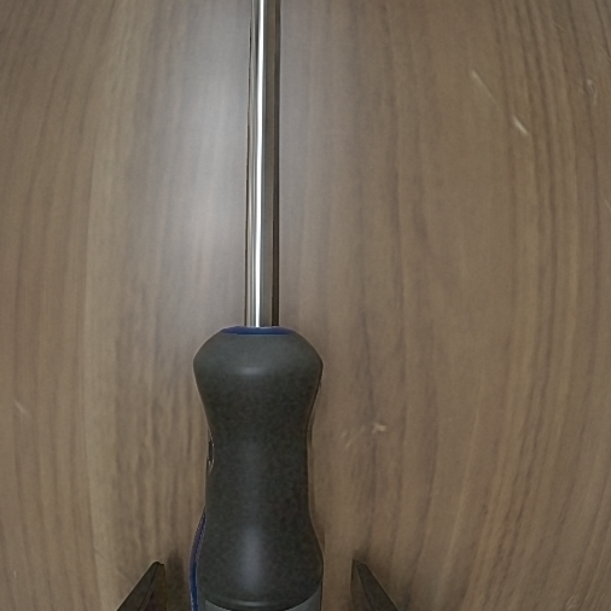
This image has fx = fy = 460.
Question: Determine if the spot at pixel 486,38 is positioned left of the end effector.
Answer: no

Question: How far sideways must you move the gripper to be aligned with the spot at pixel 184,5, in centimeters? Round it.
Answer: 2 centimeters to the left

Question: Quick check: fingertips to the spot at pixel 184,5, along the approach axis, how far, in centimeters? Round it.
Answer: 1 centimeter

Question: How far off is the spot at pixel 486,38 from whoever took this picture, in centimeters? Round it.
Answer: 10 centimeters

